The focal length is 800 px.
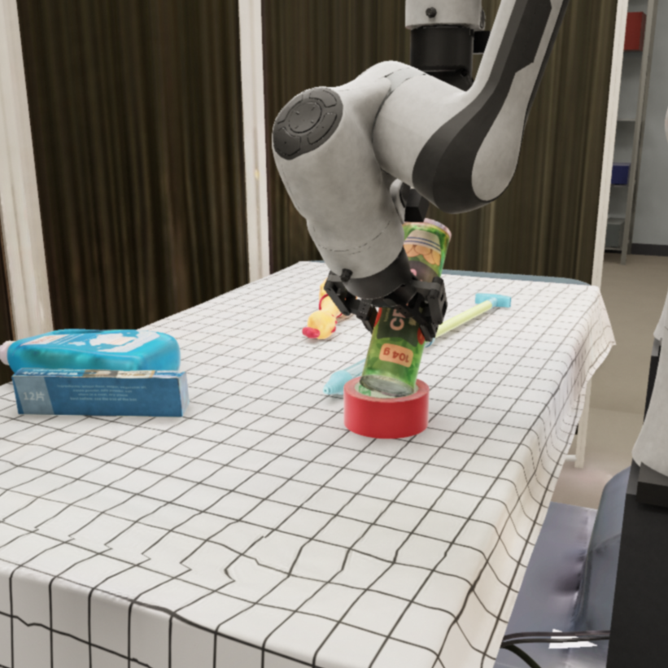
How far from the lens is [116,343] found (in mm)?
1068

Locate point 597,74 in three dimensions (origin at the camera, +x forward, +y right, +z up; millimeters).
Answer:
(2055, 671, 660)

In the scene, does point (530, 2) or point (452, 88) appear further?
point (452, 88)

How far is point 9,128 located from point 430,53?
727 millimetres

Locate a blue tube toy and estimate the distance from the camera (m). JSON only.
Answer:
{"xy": [460, 319], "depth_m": 1.358}

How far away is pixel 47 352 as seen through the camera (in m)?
1.051

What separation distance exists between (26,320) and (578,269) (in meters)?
1.455

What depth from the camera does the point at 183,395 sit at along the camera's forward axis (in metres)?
0.978

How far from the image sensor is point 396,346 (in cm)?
91.3

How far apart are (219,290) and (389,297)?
113.0 centimetres

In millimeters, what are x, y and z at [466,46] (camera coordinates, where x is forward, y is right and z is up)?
(943, 155, 335)

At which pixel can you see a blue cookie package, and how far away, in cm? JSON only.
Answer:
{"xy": [135, 401], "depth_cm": 96.6}

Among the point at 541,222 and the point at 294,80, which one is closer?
the point at 294,80

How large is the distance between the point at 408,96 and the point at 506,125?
9.2 centimetres

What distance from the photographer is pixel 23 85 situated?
1.747 m

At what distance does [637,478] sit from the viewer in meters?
0.809

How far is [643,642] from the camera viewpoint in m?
0.807

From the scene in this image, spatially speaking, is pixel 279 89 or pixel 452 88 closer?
pixel 452 88

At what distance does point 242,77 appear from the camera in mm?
1823
